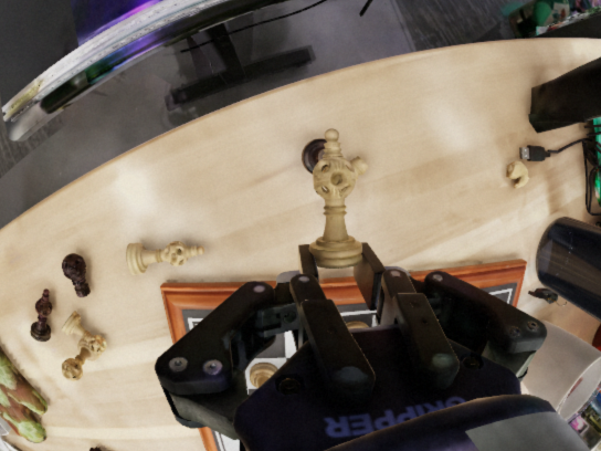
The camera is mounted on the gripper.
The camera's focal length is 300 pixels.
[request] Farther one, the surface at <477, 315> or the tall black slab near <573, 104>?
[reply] The tall black slab near <573, 104>.
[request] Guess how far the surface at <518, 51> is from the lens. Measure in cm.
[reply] 22.7 cm.
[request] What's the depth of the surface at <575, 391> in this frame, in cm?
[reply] 23.1 cm.
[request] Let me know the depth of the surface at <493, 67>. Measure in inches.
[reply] 9.1 in.
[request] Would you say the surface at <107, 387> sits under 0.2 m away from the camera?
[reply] No.
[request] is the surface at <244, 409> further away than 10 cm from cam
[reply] No.
